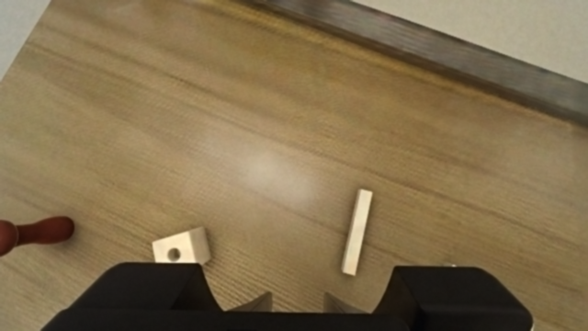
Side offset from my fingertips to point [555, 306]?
right by 207 mm
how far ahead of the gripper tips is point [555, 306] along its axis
about 29 mm
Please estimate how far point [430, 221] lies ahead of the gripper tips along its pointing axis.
about 62 mm
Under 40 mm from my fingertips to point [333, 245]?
nope
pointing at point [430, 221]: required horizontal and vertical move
right by 114 mm, up by 17 mm
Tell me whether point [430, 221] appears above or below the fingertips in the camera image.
above
